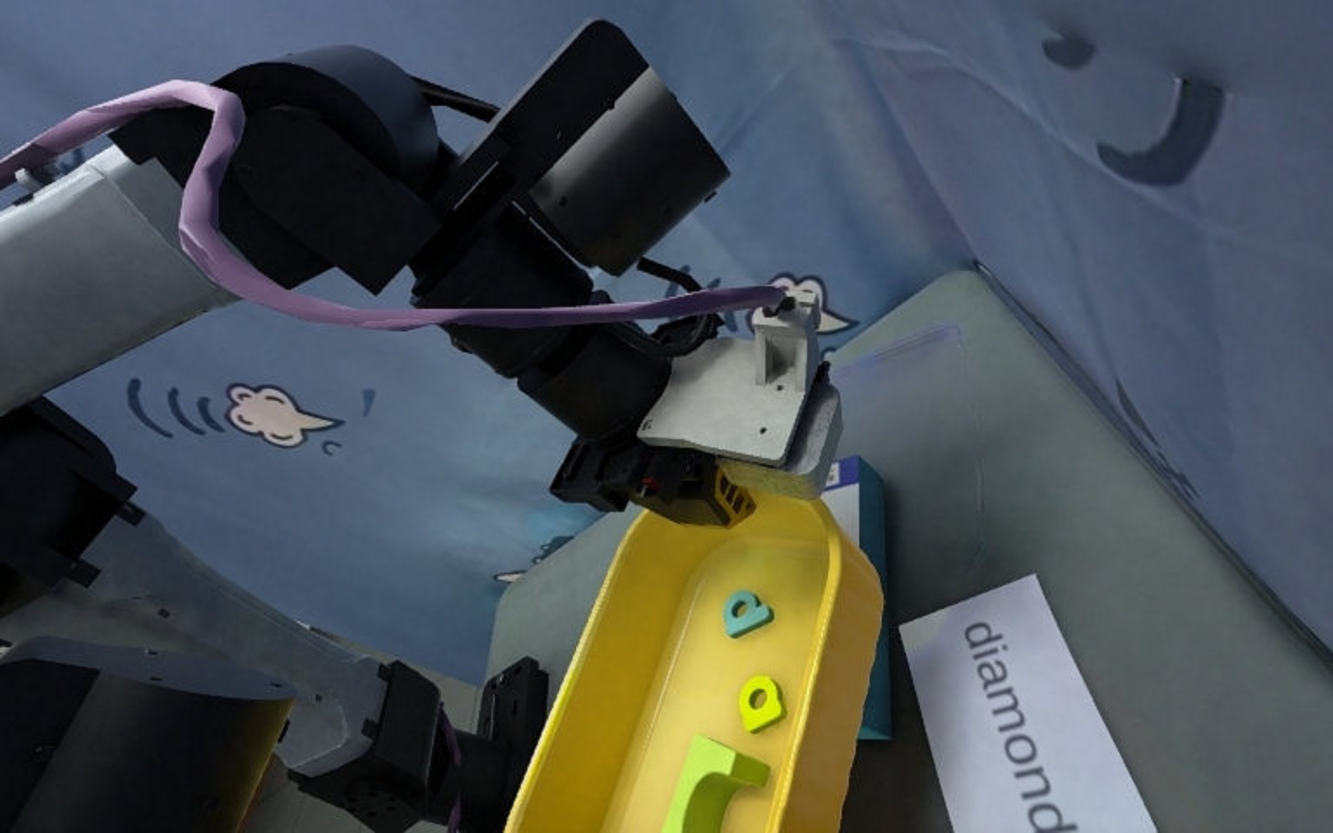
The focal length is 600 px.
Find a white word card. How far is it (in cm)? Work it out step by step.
Pixel: (1057, 773)
Edges: (935, 764), (1094, 703)
Size in the image = √((1094 - 935)² + (764 - 703)²) = 170 px
True size ≈ 7.6 cm
Depth = focal length · true size / size in the image = 600 · 7.6 / 170 = 26.8 cm
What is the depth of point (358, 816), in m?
0.398
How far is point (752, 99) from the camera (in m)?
0.407
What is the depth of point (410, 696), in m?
0.422
